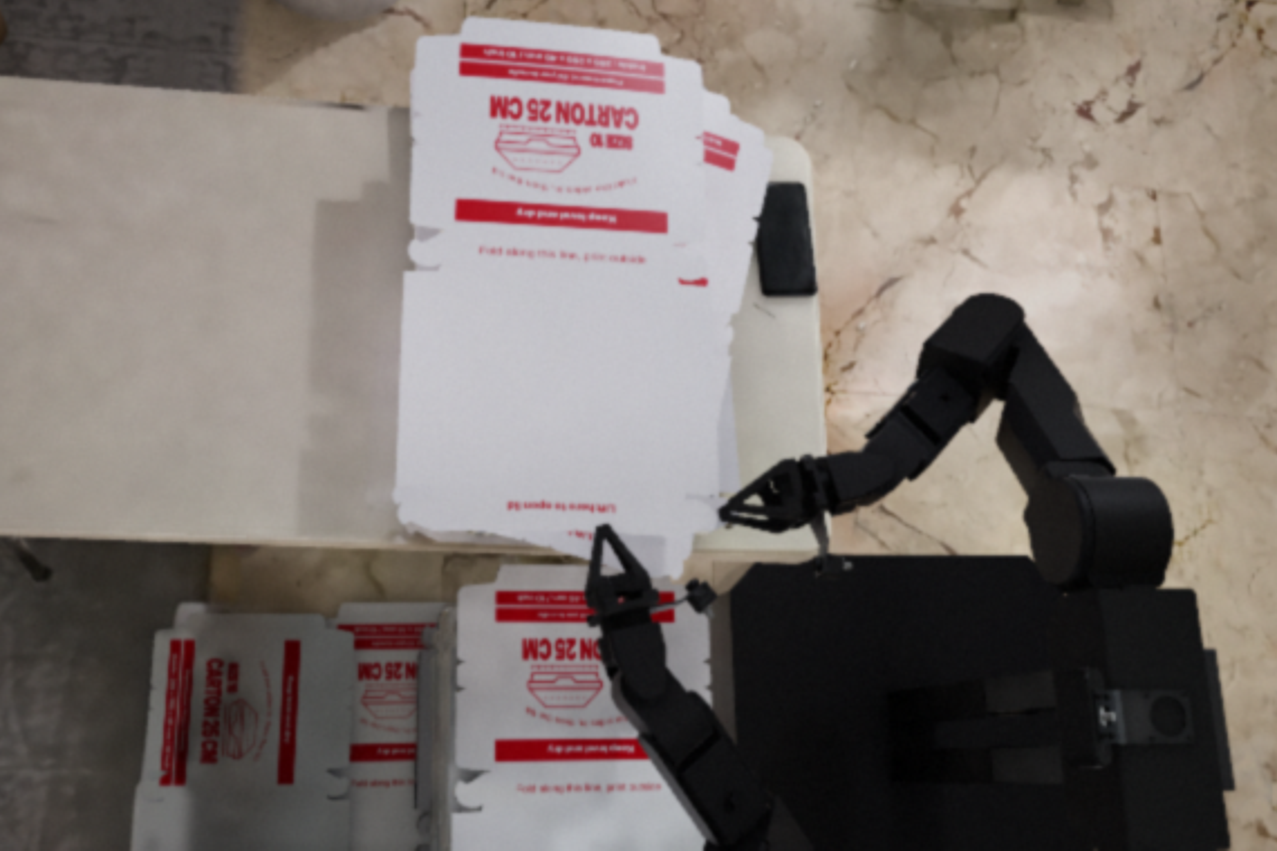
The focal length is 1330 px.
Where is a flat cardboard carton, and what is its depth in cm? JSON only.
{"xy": [547, 417], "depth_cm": 150.0}
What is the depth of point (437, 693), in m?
2.01
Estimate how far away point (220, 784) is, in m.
2.21
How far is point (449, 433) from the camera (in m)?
1.48
